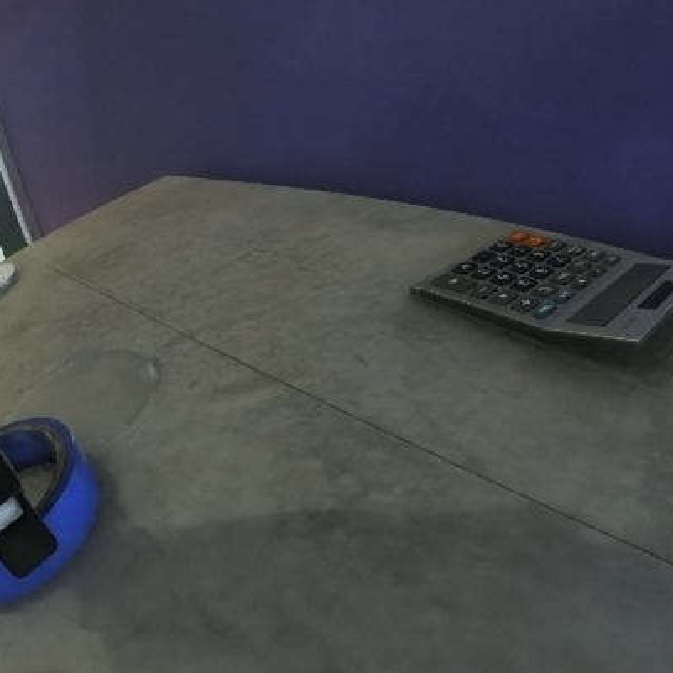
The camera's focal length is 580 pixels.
Prompt: Less than 20 cm from the camera: is that where the grey calculator at (x=616, y=318) is?
Response: no

Prompt: Which is further off, pixel (x=126, y=554) or pixel (x=252, y=672)?
Response: pixel (x=126, y=554)

Prompt: Distance, pixel (x=252, y=672) to the grey calculator at (x=616, y=318)? Roughly is fine.
Response: 21 cm

Prompt: Pixel (x=27, y=591) — depth? Roughly is fine.
Response: 20 cm

Prompt: Could you estimate how much farther pixel (x=529, y=294) is from the camera than pixel (x=422, y=425)? Roughly is fine.
Response: 5 cm

